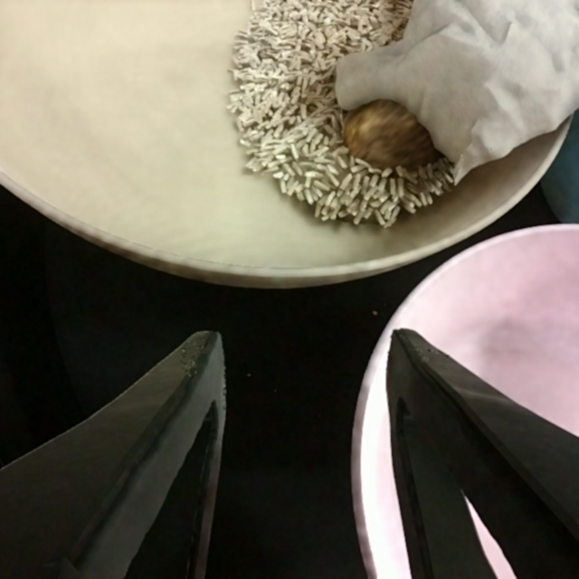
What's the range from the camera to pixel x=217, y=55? 0.187m
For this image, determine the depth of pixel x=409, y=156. 0.153m
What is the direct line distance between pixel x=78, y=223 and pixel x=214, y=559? 0.094m
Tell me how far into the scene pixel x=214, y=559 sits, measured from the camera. 0.127m
